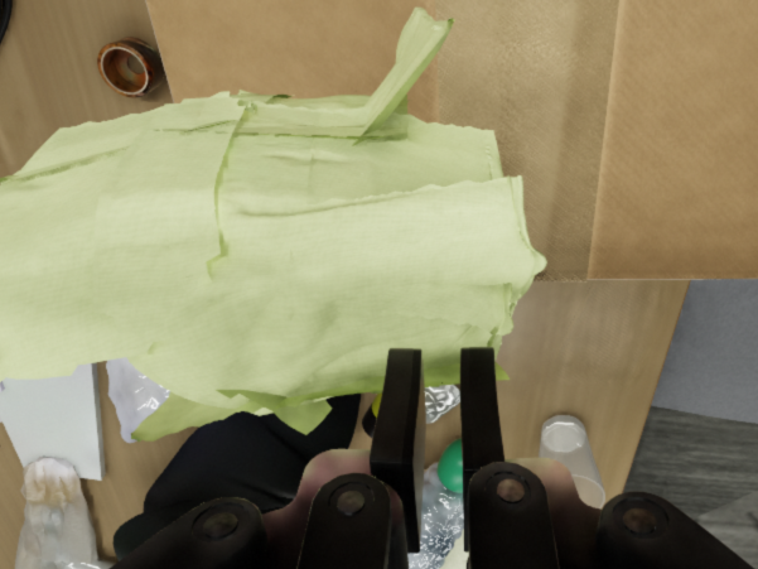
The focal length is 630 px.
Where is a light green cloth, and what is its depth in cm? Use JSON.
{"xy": [151, 249], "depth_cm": 15.0}
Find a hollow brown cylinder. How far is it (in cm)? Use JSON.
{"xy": [126, 46], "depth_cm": 54.7}
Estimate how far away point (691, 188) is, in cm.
33.9
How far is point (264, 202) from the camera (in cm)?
15.7
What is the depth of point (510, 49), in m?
0.304
